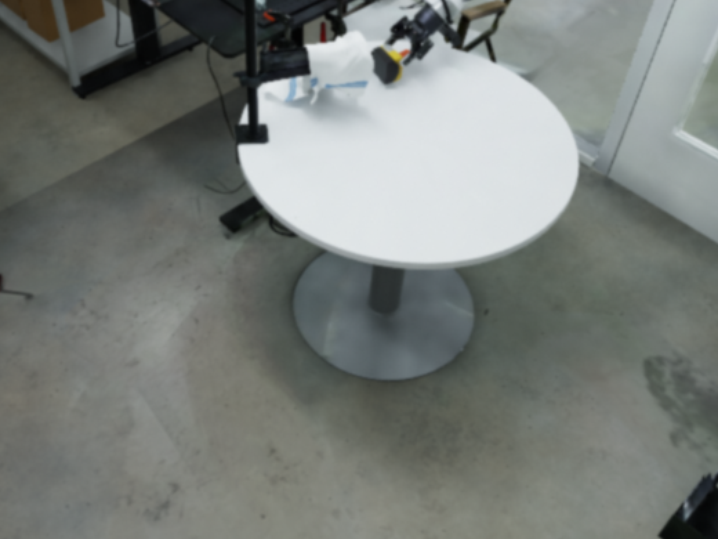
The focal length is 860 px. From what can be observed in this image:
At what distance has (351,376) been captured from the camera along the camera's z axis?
8.576 feet

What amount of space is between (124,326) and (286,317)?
50.6 centimetres

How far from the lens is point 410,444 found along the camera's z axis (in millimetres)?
2476

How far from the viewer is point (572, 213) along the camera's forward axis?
3.157 meters

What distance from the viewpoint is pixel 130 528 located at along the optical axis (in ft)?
7.373

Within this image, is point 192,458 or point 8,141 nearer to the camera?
point 192,458

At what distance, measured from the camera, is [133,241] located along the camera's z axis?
2911 millimetres

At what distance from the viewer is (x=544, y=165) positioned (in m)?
2.240

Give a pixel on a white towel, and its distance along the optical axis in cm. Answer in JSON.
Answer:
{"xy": [334, 60], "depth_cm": 211.0}

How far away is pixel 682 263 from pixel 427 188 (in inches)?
51.74

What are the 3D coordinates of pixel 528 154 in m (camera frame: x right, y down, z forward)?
(0.443, -0.303, 2.265)

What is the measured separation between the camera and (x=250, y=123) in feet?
7.213

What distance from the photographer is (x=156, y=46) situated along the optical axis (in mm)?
3477

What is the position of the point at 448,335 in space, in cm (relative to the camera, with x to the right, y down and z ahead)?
(28.1, 20.7, 273.3)

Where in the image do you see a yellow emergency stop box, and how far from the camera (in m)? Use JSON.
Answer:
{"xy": [387, 69], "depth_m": 2.356}

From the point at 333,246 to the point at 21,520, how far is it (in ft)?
3.649

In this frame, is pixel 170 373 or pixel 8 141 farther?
pixel 8 141

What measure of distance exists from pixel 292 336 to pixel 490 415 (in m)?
0.653
